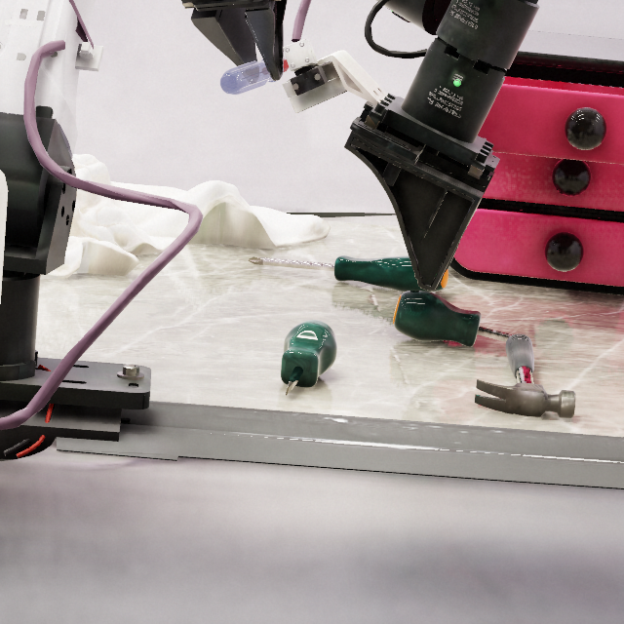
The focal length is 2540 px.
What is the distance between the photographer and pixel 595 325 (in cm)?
190.5

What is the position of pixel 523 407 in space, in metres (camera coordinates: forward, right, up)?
(1.604, 0.133, -0.060)

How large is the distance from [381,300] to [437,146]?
0.706 feet

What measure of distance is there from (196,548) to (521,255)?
0.798m

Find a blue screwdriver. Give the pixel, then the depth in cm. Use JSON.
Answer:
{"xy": [250, 73], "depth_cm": 194.1}

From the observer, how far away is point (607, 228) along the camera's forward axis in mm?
2008

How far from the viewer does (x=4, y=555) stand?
1232 millimetres

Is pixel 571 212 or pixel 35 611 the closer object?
pixel 35 611

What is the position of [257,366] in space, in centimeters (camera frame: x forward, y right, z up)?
(167.6, -3.6, -3.6)

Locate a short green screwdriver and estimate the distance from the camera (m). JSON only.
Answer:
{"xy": [315, 355], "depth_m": 1.621}

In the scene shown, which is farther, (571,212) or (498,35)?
(571,212)

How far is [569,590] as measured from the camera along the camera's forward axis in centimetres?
125.8

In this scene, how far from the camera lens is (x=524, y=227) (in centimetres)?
201.3

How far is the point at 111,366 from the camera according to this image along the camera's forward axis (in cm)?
151.5

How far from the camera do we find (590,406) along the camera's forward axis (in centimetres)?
165.0

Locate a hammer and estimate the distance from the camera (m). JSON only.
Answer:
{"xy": [520, 362], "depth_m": 1.685}

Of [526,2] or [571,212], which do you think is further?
[571,212]

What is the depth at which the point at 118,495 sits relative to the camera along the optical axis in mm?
1343

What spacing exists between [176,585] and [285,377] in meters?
0.427

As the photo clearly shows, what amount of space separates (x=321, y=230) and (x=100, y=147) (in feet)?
0.792
